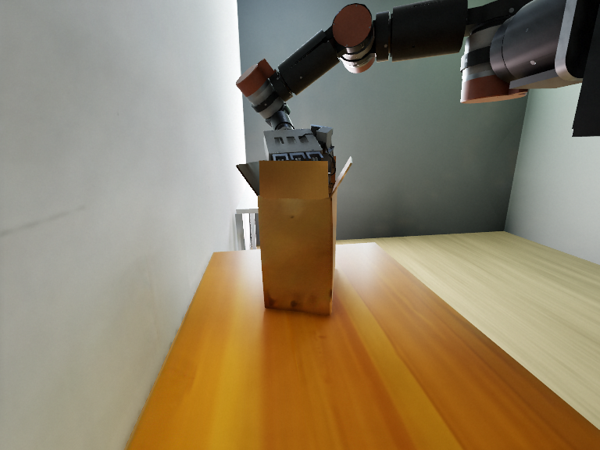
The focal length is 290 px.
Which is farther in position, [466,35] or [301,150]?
[466,35]

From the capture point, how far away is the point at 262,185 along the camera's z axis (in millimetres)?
485

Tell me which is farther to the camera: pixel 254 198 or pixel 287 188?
pixel 254 198

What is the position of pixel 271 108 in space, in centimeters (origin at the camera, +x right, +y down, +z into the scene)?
(-6.9, -28.0, 69.1)

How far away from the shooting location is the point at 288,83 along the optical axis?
0.65m

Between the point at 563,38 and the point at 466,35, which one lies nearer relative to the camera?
the point at 563,38

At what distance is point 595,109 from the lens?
1.109 feet

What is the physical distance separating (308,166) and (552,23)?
15.91 inches

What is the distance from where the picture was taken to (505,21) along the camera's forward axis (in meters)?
0.53

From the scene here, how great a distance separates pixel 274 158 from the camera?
50.4 centimetres

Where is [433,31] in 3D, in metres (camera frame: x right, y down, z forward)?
(0.277, -0.400, 0.593)

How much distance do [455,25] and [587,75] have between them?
324 millimetres

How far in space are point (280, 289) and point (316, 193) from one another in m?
0.19

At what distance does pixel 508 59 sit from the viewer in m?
0.51

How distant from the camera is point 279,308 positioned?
0.54m

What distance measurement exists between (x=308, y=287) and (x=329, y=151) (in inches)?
11.32

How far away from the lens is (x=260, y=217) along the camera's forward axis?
0.50 metres

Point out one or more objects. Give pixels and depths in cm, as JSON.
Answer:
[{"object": "brown cardboard box", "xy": [290, 287], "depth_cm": 52.2}]
